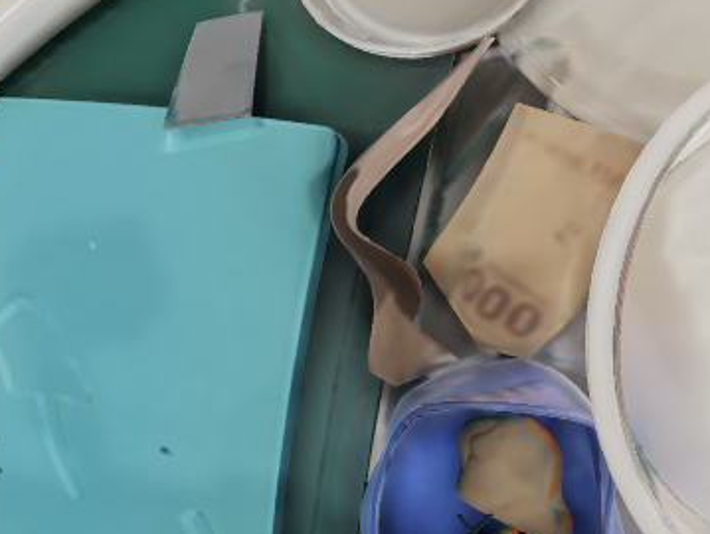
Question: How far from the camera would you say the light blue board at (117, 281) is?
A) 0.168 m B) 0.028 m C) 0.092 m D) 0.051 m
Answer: A

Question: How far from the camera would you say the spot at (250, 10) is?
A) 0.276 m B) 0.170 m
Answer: B

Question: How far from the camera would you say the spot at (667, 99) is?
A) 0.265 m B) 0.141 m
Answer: B

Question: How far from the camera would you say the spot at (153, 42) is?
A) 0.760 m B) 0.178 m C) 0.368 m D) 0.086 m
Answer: B

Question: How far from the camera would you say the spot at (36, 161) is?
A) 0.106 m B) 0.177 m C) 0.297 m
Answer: B

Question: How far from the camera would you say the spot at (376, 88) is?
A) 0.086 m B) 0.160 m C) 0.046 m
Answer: B

